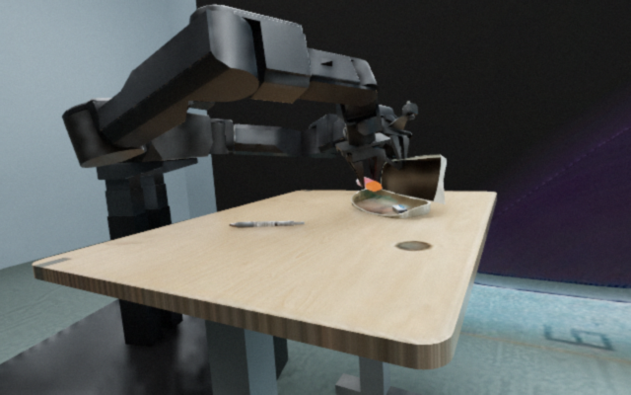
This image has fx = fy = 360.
Q: Which is nearer to the camera, would you say: the pen at pixel (270, 223) or the spot at pixel (468, 198)? Tell me briefly.
A: That's the pen at pixel (270, 223).
Q: Compute the depth of the spot at pixel (49, 342) in camera coordinates. No need to be exact. Tell me briefly.
A: It's 1.01 metres away.
Q: Where along the depth axis is the pencil case at pixel (407, 182), counting from the camera? No need to be exact. Tell me briefly.
A: Looks like 0.82 metres.
